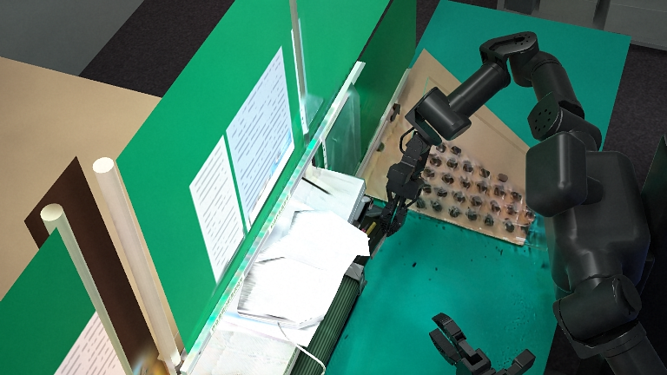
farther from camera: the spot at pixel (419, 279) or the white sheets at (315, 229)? the spot at pixel (419, 279)
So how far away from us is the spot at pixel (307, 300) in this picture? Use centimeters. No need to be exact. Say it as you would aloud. one hundred sixty-seven centimetres
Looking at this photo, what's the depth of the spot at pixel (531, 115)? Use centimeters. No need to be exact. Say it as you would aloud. one hundred eighty-six centimetres
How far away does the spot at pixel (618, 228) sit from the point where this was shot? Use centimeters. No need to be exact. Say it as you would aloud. one hundred fifty-seven centimetres
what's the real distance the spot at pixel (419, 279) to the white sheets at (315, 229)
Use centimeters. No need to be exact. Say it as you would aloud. forty-seven centimetres
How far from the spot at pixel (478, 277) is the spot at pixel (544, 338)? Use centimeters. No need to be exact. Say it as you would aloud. twenty-three centimetres
